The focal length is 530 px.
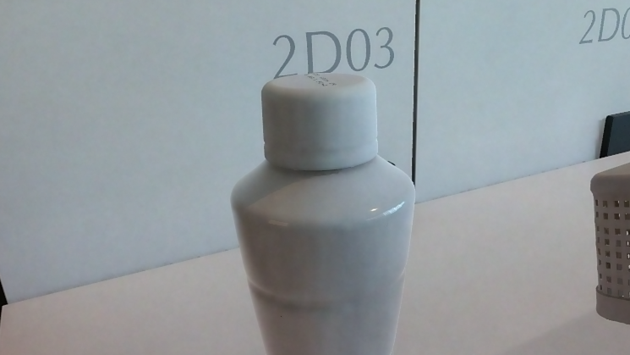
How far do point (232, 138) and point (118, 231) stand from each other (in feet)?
0.393

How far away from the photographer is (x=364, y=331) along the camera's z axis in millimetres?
182

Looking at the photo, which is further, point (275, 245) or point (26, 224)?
point (26, 224)

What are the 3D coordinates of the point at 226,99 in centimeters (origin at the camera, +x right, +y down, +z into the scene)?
(-7.3, -6.4, 44.0)

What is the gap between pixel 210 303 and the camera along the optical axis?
38.5 cm

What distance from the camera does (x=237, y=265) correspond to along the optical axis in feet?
1.437

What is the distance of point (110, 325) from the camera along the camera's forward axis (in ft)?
1.198

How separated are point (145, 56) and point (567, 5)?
1.472 feet

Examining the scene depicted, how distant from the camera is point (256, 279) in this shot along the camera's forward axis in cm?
18.2

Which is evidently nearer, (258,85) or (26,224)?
(26,224)

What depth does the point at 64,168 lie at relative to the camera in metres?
0.401

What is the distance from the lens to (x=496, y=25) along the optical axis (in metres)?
0.541

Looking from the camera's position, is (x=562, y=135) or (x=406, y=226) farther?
(x=562, y=135)

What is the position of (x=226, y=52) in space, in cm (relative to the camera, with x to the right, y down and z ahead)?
(-7.1, -10.0, 42.9)

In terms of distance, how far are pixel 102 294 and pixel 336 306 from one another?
0.291 meters

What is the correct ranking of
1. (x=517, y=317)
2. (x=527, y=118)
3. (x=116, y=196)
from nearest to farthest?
(x=517, y=317) → (x=116, y=196) → (x=527, y=118)

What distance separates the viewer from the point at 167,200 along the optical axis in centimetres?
44.2

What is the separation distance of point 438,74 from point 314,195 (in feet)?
1.296

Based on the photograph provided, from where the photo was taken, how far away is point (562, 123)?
2.057ft

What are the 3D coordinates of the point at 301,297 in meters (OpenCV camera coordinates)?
(-0.004, 0.040, 0.173)

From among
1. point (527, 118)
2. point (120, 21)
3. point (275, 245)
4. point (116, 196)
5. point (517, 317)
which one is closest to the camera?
point (275, 245)

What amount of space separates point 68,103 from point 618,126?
627 mm
